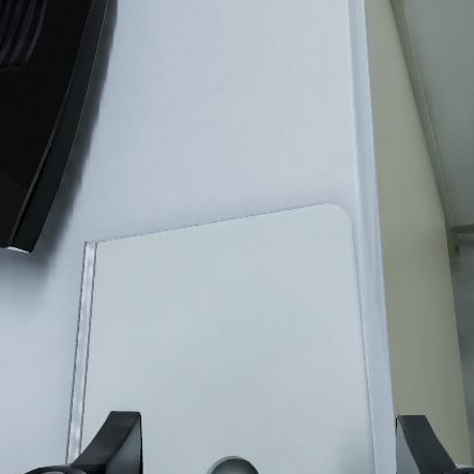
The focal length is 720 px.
In image terms, is the thin rectangular plate near (x=77, y=392) left of the end effector? (yes/no)
Yes.
How far should you strafe to line up with the spot at (x=373, y=294)? A rough figure will do.
Looks like 4 cm right.
Left/right offset of the spot at (x=11, y=440) with respect to the end effector? A rough figure will do.
10 cm left, approximately.
Report the depth value at the thin rectangular plate near (x=77, y=392). A rough figure will do.
Estimated at 23 cm.
Report the depth value at the spot at (x=11, y=440). A rough figure will do.
Looks like 26 cm.
how far till the fingertips are even with the spot at (x=373, y=294)
A rough figure will do.
10 cm along the approach axis.
